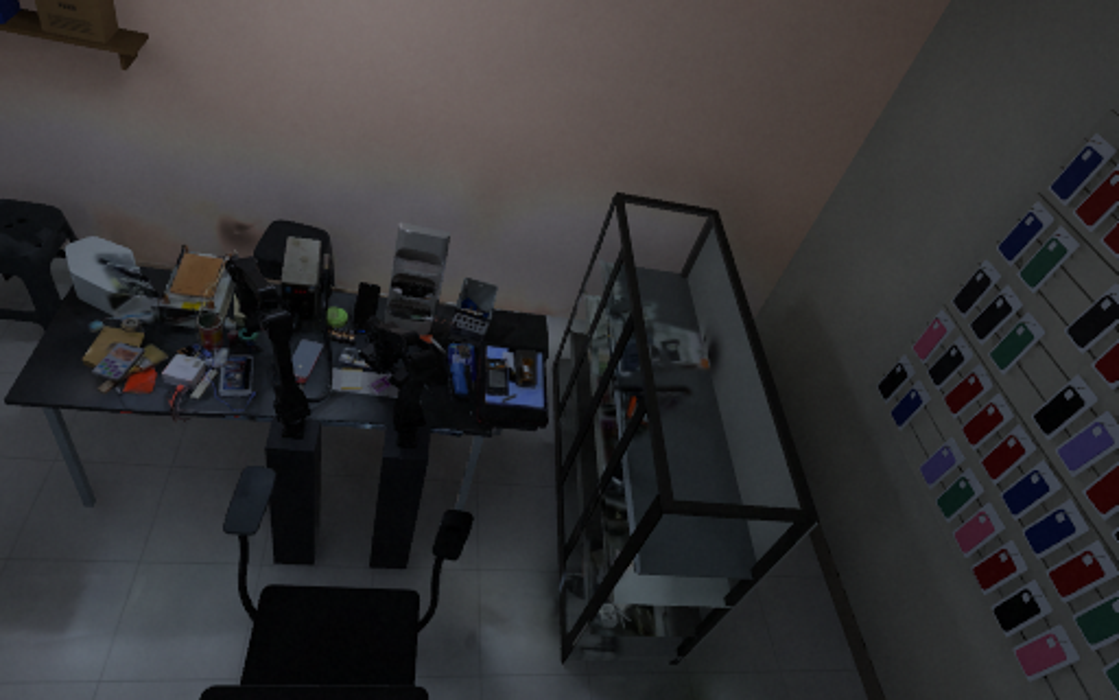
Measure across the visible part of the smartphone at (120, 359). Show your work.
Actual size: about 13.3 cm
Edges: (104, 378), (134, 345)
Size in pixels = sqrt((134 - 104)^2 + (378 - 345)^2) = 45 px
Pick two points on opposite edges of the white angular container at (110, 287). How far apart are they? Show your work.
Actual size: about 22.5 cm
Edges: (102, 310), (126, 247)
Size in pixels = sqrt((126 - 102)^2 + (310 - 247)^2) = 67 px
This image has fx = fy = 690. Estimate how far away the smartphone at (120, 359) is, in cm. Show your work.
Distance = focal length * actual size / size in pixels = 690 * 13.3 / 45 = 203.9 cm
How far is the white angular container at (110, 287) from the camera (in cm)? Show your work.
Distance = focal length * actual size / size in pixels = 690 * 22.5 / 67 = 231.7 cm
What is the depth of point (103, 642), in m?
2.25
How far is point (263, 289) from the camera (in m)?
1.91
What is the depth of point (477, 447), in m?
2.43
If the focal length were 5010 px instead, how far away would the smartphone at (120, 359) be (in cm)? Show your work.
Distance = focal length * actual size / size in pixels = 5010 * 13.3 / 45 = 1480.7 cm
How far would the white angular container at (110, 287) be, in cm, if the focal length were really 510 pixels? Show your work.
Distance = focal length * actual size / size in pixels = 510 * 22.5 / 67 = 171.3 cm
